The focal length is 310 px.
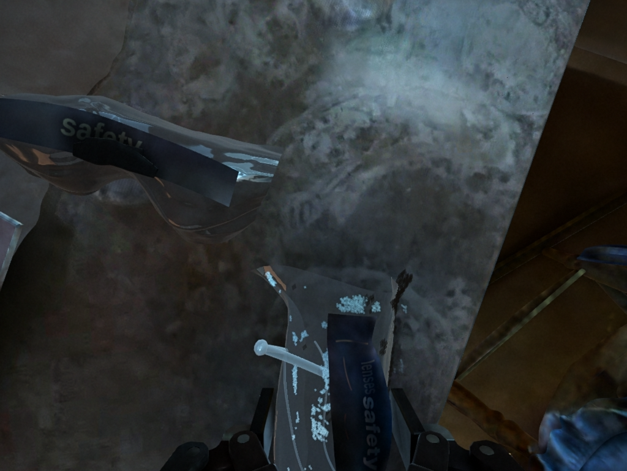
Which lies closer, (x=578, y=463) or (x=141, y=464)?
(x=141, y=464)

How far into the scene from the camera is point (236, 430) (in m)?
0.14

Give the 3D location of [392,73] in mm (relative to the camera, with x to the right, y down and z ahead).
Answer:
(47, -97, 187)

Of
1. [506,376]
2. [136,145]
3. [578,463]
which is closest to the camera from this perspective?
[136,145]

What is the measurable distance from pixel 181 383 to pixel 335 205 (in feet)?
0.49

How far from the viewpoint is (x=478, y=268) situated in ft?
0.64

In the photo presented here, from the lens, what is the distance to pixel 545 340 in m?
0.77

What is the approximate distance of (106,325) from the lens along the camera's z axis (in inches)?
7.72

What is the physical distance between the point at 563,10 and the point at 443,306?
0.19m

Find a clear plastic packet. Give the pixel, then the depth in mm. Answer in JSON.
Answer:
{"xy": [161, 154], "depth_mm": 139}

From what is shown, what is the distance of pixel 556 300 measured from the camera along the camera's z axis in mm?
758

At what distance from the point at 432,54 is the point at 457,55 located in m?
0.01

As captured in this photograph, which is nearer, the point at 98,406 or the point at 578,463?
the point at 98,406

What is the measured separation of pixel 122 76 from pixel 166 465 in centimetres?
20.2

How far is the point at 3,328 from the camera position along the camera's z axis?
0.20m

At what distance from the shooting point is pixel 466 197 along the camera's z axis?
192 millimetres

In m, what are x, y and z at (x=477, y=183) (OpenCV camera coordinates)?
(0.101, -0.032, 0.191)

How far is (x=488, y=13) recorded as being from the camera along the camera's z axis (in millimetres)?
185
